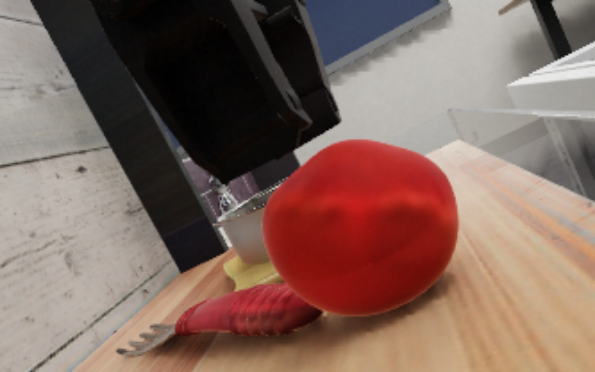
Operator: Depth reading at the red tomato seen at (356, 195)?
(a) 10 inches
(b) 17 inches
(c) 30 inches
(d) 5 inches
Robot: d
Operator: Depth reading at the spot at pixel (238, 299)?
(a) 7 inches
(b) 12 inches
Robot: a
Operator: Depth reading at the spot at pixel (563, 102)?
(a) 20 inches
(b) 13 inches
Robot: a
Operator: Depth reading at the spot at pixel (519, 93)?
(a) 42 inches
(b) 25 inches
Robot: b
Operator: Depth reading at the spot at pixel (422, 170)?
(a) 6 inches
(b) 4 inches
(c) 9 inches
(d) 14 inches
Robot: a
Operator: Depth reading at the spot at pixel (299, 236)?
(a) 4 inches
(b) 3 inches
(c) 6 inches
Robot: c
